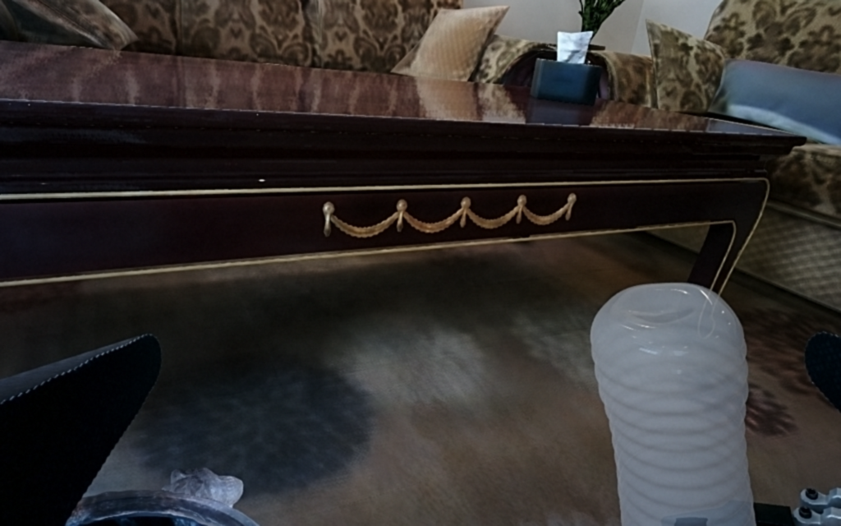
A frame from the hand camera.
Input: Tell me the horizontal and vertical moves to align the end effector with the translucent plastic bottle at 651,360. (in inches) Reply in plain English.
Output: I'd say 2.8 in to the right and 2.0 in down.
Input: How far ahead of the fingertips, along the approach axis, is the translucent plastic bottle, in inches? Reply in plain English.
Output: Roughly 3.4 in ahead of the tips.
Input: What is the fingertip distance to the surface at 756,515, in inches? Reply in plain English.
Output: Estimated at 10.4 in.
Input: Teleop check — nudging the hand 2 in forward, would it still be short of the surface at 788,513? Reply YES or NO.
Output: YES
Input: Can you confirm the surface at 788,513 lies to the right of the end effector? Reply YES or NO.
Output: YES
